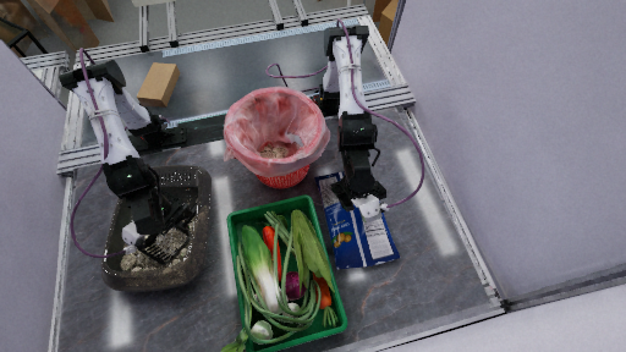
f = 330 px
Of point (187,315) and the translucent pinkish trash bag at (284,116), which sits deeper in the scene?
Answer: The translucent pinkish trash bag at (284,116).
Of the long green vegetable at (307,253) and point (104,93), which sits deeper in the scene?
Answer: The long green vegetable at (307,253).
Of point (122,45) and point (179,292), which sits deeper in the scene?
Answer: Point (122,45).
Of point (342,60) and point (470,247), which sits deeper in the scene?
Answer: Point (470,247).
